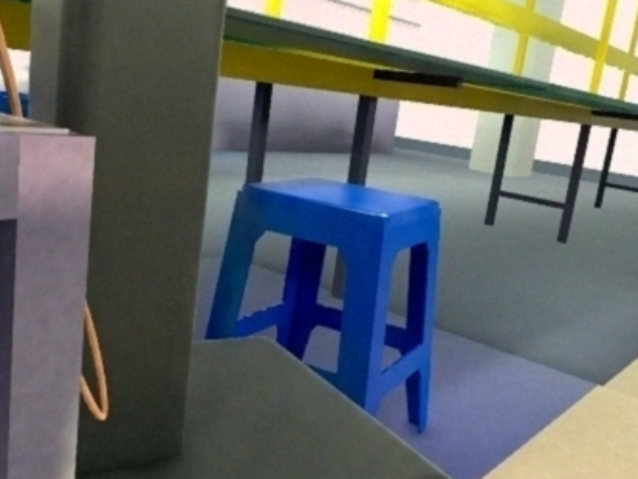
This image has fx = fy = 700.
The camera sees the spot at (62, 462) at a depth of 32.5cm.
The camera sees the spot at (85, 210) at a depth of 30.3cm.
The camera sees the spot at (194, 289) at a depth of 65.0cm.
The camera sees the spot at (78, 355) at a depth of 31.8cm.
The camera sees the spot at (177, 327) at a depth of 64.4cm.
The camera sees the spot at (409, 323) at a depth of 135.8cm.
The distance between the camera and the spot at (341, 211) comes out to 108.1cm.
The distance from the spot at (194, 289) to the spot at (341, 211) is 46.5cm.
